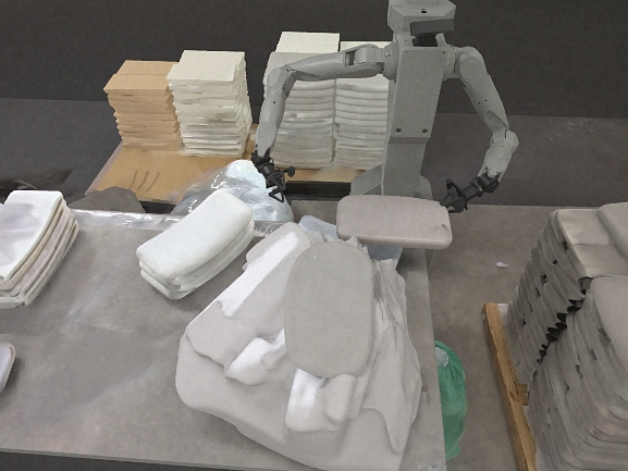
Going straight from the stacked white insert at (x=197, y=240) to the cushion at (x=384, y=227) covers 0.7 metres.
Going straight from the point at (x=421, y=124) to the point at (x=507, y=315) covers 1.1 metres.
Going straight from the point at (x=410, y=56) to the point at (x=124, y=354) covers 1.6 metres.
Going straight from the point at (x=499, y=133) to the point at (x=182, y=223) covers 1.5 metres.
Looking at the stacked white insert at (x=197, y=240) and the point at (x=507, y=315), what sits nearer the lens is the stacked white insert at (x=197, y=240).
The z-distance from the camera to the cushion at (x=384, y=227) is 1.7 metres.
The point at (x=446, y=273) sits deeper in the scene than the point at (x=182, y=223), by 1.0 metres.
